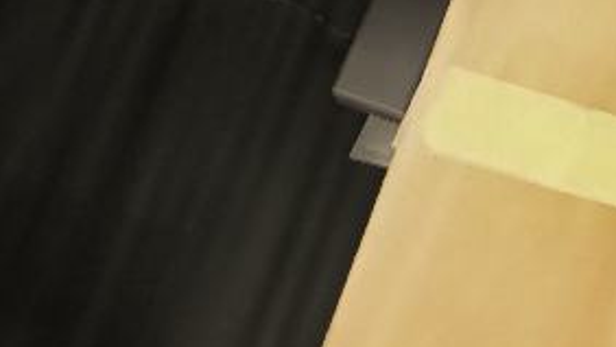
> Work out which of the point at (396, 190) and the point at (392, 18) is closer to the camera.
The point at (396, 190)
> The point at (396, 190) to the point at (427, 103), how far?
2.6 centimetres
> How far from the camera would you say the point at (435, 138) is?
34.4 centimetres
> the depth at the point at (427, 103)?
34.7 centimetres
> What is the distance between the camera and the point at (505, 310)?
32.9 centimetres
